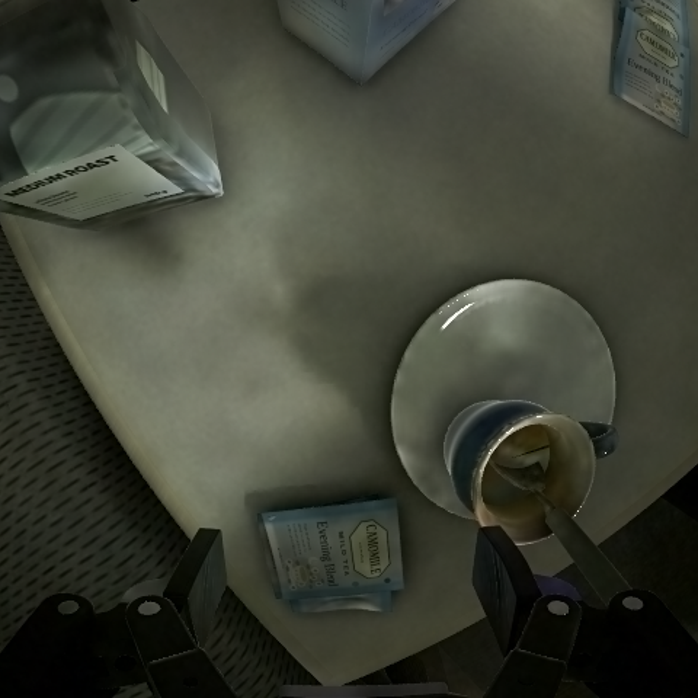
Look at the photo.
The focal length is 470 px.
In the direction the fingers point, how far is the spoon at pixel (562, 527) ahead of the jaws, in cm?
3.2

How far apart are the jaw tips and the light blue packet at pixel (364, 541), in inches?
4.8

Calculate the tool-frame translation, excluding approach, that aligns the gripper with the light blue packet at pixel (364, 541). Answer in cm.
right 1.0 and down 6.1

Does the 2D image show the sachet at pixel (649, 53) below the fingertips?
no

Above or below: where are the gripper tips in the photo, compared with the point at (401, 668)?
above

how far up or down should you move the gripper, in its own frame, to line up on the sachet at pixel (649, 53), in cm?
up 25.8

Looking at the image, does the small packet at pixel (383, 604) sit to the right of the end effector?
yes

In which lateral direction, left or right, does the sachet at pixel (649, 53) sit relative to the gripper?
right

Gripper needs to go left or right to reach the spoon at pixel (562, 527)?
right

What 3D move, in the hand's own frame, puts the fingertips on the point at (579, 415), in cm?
right 14.1, up 1.0 and forward 11.3

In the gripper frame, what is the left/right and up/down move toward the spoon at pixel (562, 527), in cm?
right 9.4 and down 1.8

